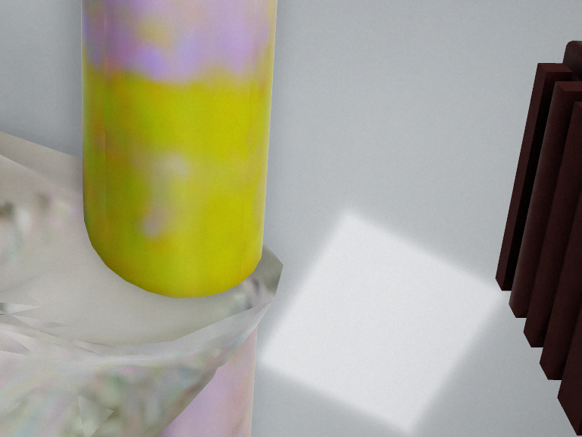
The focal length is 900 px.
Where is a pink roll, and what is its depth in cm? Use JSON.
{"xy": [148, 127], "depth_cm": 13.7}
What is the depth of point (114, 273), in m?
0.147
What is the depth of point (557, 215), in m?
0.067
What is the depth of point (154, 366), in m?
0.147
